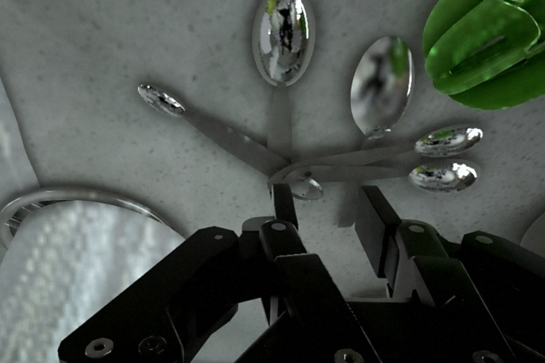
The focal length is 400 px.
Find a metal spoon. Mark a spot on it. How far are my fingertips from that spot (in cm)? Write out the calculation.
Where the fingertips would meet: at (321, 205), depth ≈ 17.1 cm
Metal spoon: at (383, 64), depth ≈ 19.5 cm
Ahead = object depth - fingertip depth = 19.5 - 17.1 = 2.4 cm
Right of the fingertips ≈ 3.4 cm
Down from the fingertips ≈ -6.8 cm
Total distance = sqrt(ahead^2 + right^2 + down^2) = sqrt(2.4^2 + 3.4^2 + (-6.8)^2) = 8.0 cm
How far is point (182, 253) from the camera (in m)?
0.109
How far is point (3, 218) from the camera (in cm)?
28.6
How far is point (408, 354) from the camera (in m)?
0.081
